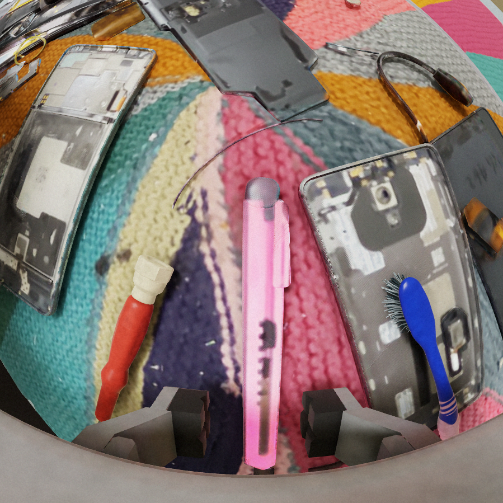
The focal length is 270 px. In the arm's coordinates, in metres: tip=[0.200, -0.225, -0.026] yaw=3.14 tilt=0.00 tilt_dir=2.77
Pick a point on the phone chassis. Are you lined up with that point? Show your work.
Phone chassis: at (64, 176)
Where the gripper would land: (254, 379)
Error right in the image: about -0.097 m
Error up in the image: about 0.089 m
Image right, in the arm's axes = (cos(yaw), sin(yaw)) = (cos(3.14), sin(3.14)) = (-1.000, 0.002)
Image up, in the arm's axes = (-sin(yaw), cos(yaw)) = (-0.002, -1.000)
Move = error right * image right + error up * image up = -0.097 * (-1.000, 0.002) + 0.089 * (-0.002, -1.000) = (0.097, -0.089) m
Goal = tip + move = (0.200, -0.225) + (0.097, -0.089) = (0.297, -0.314) m
Distance to move = sqrt(0.097^2 + (-0.089)^2) = 0.132 m
Lined up (within 0.02 m)? 0.132 >= 0.02, so no
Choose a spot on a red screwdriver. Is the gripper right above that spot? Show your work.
Red screwdriver: at (157, 278)
Where the gripper would land: (254, 379)
Error right in the image: about -0.038 m
Error up in the image: about 0.042 m
Image right, in the arm's axes = (cos(yaw), sin(yaw)) = (cos(3.14), sin(3.14)) = (-1.000, 0.002)
Image up, in the arm's axes = (-sin(yaw), cos(yaw)) = (-0.002, -1.000)
Move = error right * image right + error up * image up = -0.038 * (-1.000, 0.002) + 0.042 * (-0.002, -1.000) = (0.038, -0.042) m
Goal = tip + move = (0.200, -0.225) + (0.038, -0.042) = (0.238, -0.267) m
Distance to move = sqrt(0.038^2 + (-0.042)^2) = 0.057 m
Lined up (within 0.02 m)? 0.057 >= 0.02, so no
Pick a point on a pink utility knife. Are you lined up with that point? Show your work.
Pink utility knife: at (257, 304)
Where the gripper would land: (254, 379)
Error right in the image: about 0.001 m
Error up in the image: about 0.033 m
Image right, in the arm's axes = (cos(yaw), sin(yaw)) = (cos(3.14), sin(3.14)) = (-1.000, 0.002)
Image up, in the arm's axes = (-sin(yaw), cos(yaw)) = (-0.002, -1.000)
Move = error right * image right + error up * image up = 0.001 * (-1.000, 0.002) + 0.033 * (-0.002, -1.000) = (-0.001, -0.033) m
Goal = tip + move = (0.200, -0.225) + (-0.001, -0.033) = (0.199, -0.258) m
Distance to move = sqrt((-0.001)^2 + (-0.033)^2) = 0.033 m
Lined up (within 0.02 m)? 0.033 >= 0.02, so no
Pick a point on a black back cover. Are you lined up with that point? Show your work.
Black back cover: at (482, 161)
Where the gripper would land: (254, 379)
Error right in the image: about 0.136 m
Error up in the image: about 0.109 m
Image right, in the arm's axes = (cos(yaw), sin(yaw)) = (cos(3.14), sin(3.14)) = (-1.000, 0.002)
Image up, in the arm's axes = (-sin(yaw), cos(yaw)) = (-0.002, -1.000)
Move = error right * image right + error up * image up = 0.136 * (-1.000, 0.002) + 0.109 * (-0.002, -1.000) = (-0.136, -0.109) m
Goal = tip + move = (0.200, -0.225) + (-0.136, -0.109) = (0.064, -0.334) m
Distance to move = sqrt((-0.136)^2 + (-0.109)^2) = 0.174 m
Lined up (within 0.02 m)? 0.174 >= 0.02, so no
